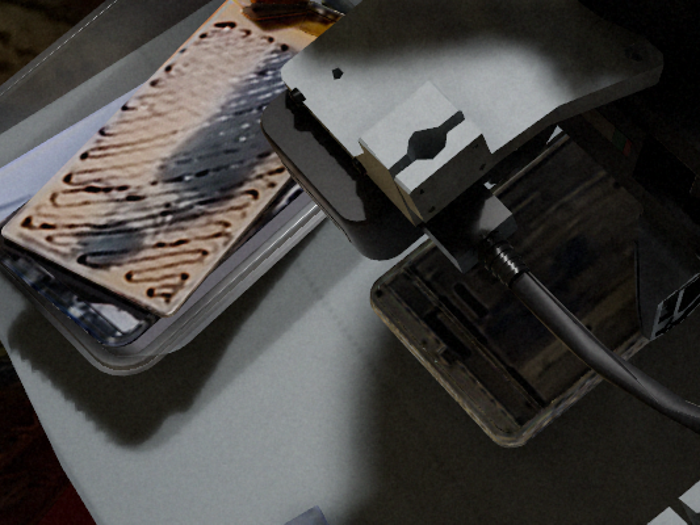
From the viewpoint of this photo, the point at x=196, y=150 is 532 millimetres away.
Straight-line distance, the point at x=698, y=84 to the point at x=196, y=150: 205 millimetres.
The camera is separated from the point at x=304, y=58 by 373 millimetres.
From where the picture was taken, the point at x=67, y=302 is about 499 millimetres away.
